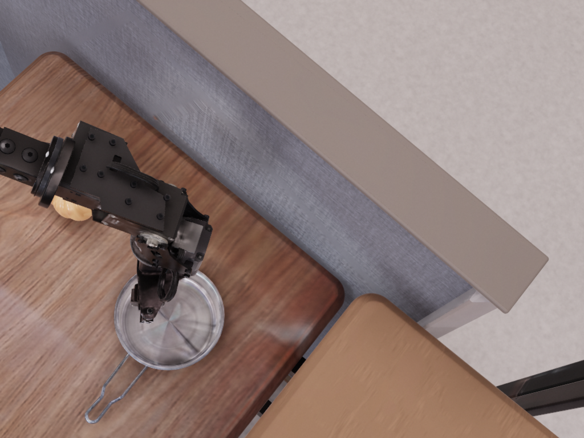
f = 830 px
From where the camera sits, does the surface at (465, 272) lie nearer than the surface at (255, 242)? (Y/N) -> Y.
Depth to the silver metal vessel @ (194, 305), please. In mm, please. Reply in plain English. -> The depth is 792 millimeters.
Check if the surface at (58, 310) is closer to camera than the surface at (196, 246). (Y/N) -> N.
